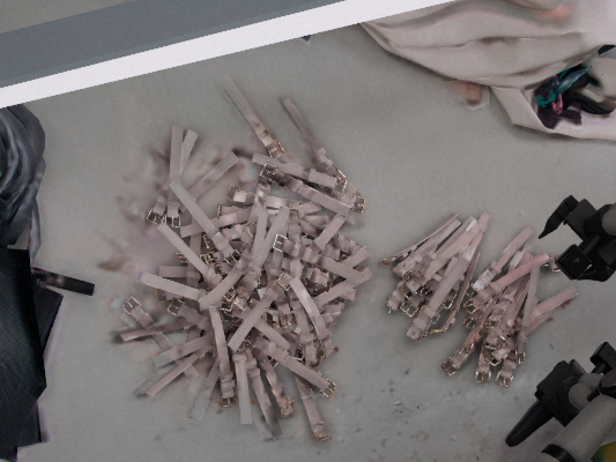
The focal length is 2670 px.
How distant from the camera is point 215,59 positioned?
14.431 ft

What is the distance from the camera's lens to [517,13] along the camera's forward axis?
14.633 feet

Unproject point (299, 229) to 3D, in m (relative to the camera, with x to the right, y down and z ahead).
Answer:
(-0.013, -0.003, 4.310)

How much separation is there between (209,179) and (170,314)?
23.2 centimetres

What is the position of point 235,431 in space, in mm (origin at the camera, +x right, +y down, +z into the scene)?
(-117, 322, 4281)

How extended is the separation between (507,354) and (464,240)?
203 mm

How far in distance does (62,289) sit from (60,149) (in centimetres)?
22.8

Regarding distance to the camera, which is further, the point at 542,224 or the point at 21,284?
the point at 542,224

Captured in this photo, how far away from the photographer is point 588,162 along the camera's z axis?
4.581m

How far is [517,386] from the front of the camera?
4454 mm

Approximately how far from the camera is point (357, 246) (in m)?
4.403

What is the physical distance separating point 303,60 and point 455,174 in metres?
0.323

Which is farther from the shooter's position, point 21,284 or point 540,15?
point 540,15

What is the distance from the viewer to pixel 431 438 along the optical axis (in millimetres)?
4387

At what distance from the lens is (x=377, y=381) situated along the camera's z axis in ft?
14.357

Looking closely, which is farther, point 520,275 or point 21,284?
point 520,275

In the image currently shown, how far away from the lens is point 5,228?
4.199 meters
